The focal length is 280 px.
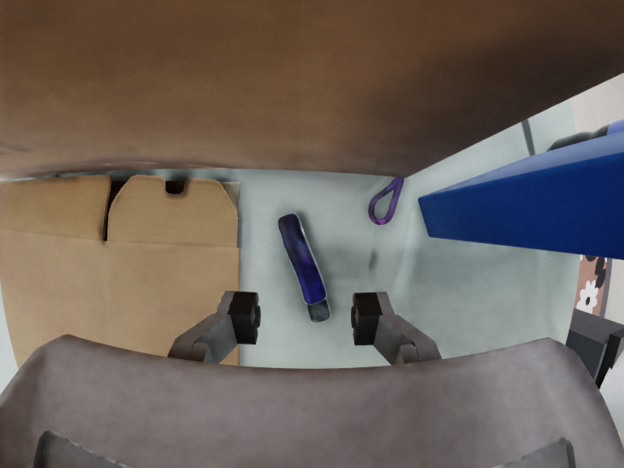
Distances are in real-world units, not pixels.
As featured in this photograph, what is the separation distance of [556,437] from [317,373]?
0.07 meters

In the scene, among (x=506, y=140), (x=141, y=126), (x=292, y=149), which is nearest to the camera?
(x=141, y=126)

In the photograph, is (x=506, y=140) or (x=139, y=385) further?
(x=506, y=140)

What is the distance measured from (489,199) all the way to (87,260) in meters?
0.27

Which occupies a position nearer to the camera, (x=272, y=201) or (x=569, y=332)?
(x=272, y=201)

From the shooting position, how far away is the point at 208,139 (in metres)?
0.13

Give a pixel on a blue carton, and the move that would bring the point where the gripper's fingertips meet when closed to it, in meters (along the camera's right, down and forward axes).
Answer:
(548, 195), offset (0.093, -0.046, -0.045)

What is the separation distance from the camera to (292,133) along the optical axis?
12.1 centimetres

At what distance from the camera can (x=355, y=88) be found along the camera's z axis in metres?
0.07

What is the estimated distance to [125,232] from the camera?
6.98 inches

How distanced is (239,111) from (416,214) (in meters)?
0.17

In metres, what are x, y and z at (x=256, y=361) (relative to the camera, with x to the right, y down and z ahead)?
(-0.047, 0.109, 0.220)

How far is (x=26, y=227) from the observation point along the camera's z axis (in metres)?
0.17

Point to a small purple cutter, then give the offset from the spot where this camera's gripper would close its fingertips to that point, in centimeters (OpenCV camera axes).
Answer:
(315, 296), offset (0.6, 1.6, 8.0)

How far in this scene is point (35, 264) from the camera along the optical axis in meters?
0.17

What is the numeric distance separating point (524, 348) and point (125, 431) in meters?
0.12

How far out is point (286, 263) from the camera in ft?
0.71

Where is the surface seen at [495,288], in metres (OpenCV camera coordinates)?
(0.169, 0.050, 0.218)

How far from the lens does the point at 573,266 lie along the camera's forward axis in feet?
0.71
